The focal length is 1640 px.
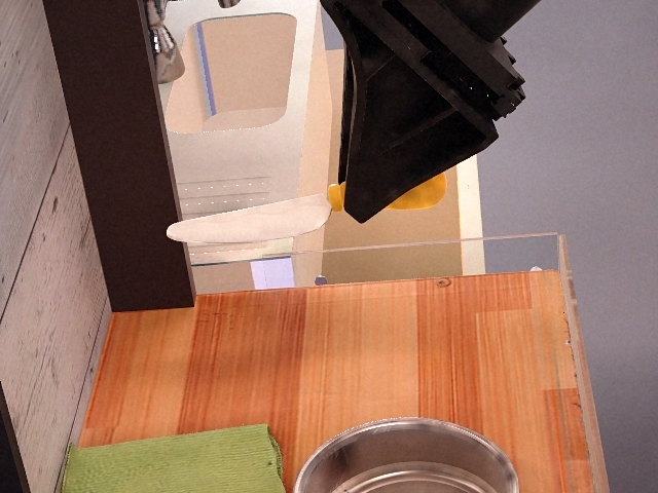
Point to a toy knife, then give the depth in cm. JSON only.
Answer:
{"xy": [234, 222], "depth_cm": 74.7}

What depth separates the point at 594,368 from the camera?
5.438ft

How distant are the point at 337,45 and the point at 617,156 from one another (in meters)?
0.51

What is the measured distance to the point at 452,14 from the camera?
671mm

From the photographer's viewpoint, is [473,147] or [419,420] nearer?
[473,147]

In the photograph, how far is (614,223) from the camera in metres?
1.88

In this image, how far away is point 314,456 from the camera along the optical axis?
2.423ft

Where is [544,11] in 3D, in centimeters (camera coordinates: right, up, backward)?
(30.8, 33.6, -235.3)

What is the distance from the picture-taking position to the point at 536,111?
6.930 feet

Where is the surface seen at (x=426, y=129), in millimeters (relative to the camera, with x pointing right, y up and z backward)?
(42, 51, -716)

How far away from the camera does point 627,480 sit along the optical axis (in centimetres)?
151.4

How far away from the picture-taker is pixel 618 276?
178.6 centimetres

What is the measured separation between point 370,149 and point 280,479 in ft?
0.53

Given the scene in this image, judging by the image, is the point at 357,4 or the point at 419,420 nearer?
the point at 357,4

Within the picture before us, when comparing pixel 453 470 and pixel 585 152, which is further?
pixel 585 152

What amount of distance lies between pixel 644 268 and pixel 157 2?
34.57 inches

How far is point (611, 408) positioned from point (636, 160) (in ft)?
1.55

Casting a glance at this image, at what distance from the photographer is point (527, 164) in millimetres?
2003
